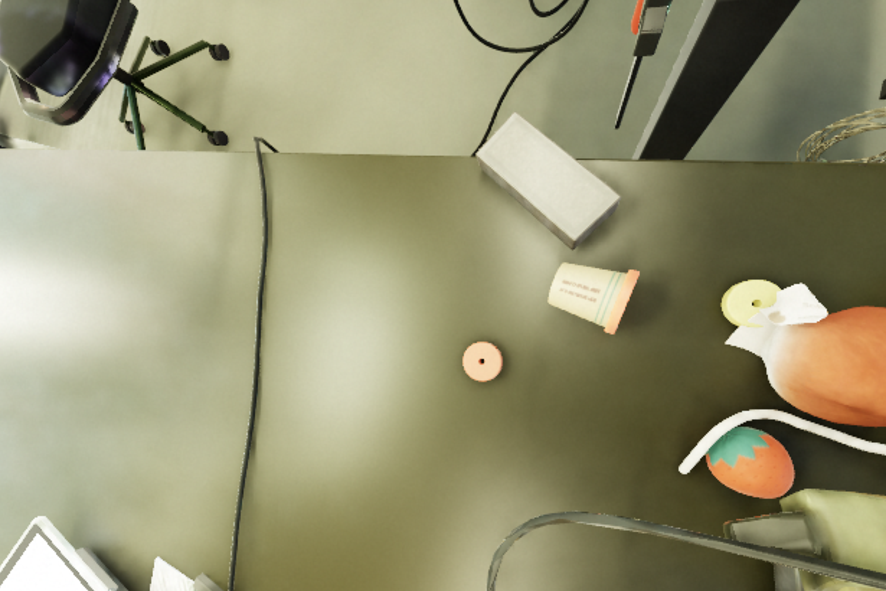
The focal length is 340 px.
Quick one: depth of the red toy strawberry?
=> 238 mm
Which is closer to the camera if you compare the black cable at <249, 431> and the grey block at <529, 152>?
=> The grey block
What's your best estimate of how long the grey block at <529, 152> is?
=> 127 mm
